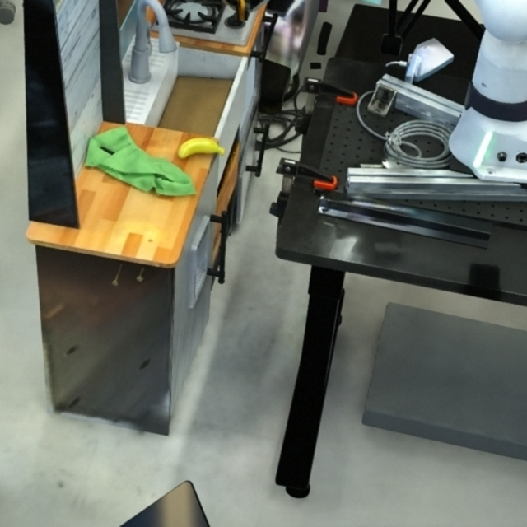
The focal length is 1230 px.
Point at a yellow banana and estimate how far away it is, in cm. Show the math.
Location: (194, 143)
Edges: (179, 148), (219, 146)
Apparent span = √((219 − 179)² + (148 − 146)²) = 40 px
Real span ≈ 8.3 cm
Depth = focal length × real span ÷ apparent span = 1230 × 8.3 ÷ 40 = 255.2 cm
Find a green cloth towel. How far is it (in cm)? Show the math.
Location: (116, 161)
Edges: (89, 139), (192, 184)
Apparent span = √((192 − 89)² + (184 − 139)²) = 112 px
Real span ≈ 23.4 cm
Depth = focal length × real span ÷ apparent span = 1230 × 23.4 ÷ 112 = 257.0 cm
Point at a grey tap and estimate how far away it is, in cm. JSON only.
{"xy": [168, 44], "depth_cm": 253.4}
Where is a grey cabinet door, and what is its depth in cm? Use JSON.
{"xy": [197, 281], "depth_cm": 261.4}
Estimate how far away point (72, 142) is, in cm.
236.3
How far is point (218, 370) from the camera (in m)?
2.85
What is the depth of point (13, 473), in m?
2.59
